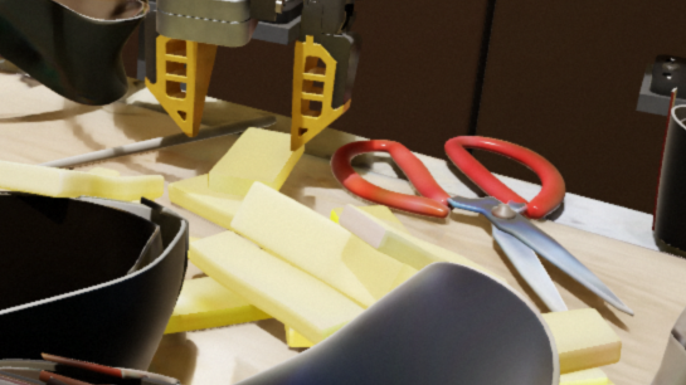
<question>How far off is the red handled scissors located at <500, 215> from whoever took this picture, in centimetres? No need to be exact. Say it as you would aloud.</question>
<answer>sixty centimetres</answer>
<question>Work out how far the red handled scissors located at <500, 215> is from the point at <626, 62>. Measure in centimetres. No need to be exact. Say it as you would aloud.</question>
<answer>one hundred ten centimetres</answer>
<question>Tell which is farther away: the yellow foam strip located at <573, 383> or the point at <259, 48>.</question>
<answer>the point at <259, 48></answer>
<question>Is the point at <385, 351> in excess of 36 centimetres from the lens?</question>
<answer>no</answer>
